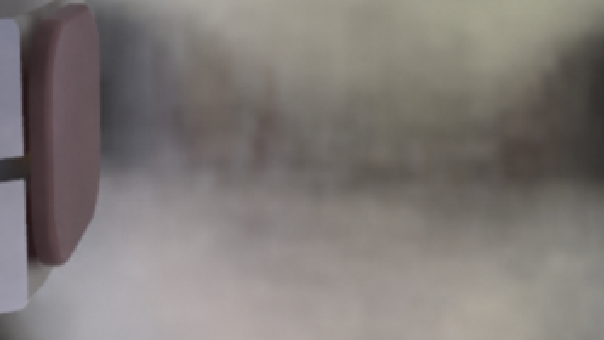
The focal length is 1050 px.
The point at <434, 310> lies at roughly 17.9 cm from the camera.
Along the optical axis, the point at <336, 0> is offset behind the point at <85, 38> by 3.9 cm.
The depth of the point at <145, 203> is 18.0 cm.
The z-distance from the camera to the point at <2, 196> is 11.6 cm.
